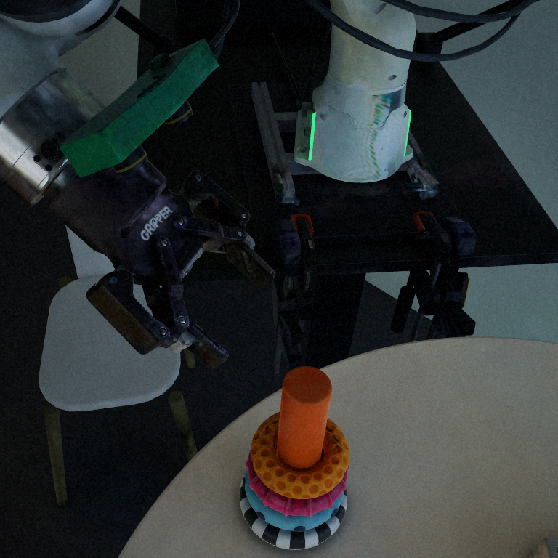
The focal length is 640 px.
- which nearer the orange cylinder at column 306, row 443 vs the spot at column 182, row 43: the orange cylinder at column 306, row 443
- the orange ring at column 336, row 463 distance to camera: 565mm
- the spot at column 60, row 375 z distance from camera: 1497mm
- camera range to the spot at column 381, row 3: 816mm
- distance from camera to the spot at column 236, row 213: 520mm
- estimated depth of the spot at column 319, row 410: 508mm
